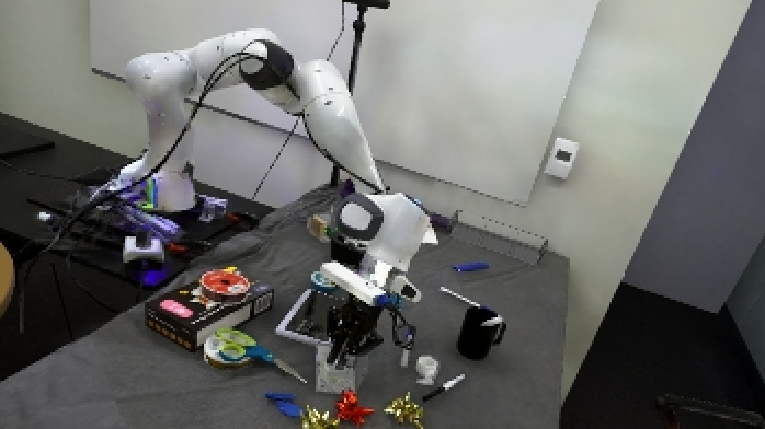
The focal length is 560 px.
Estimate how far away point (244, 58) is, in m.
1.119
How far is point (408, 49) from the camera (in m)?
1.893
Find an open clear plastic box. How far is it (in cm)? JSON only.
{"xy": [327, 379], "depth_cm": 106.8}
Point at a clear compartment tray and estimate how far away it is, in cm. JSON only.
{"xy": [533, 244], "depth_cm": 195.8}
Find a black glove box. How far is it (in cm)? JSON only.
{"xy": [172, 311], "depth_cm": 111.2}
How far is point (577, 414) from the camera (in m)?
2.400
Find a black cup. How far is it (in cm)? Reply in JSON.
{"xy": [478, 349], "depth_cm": 127.4}
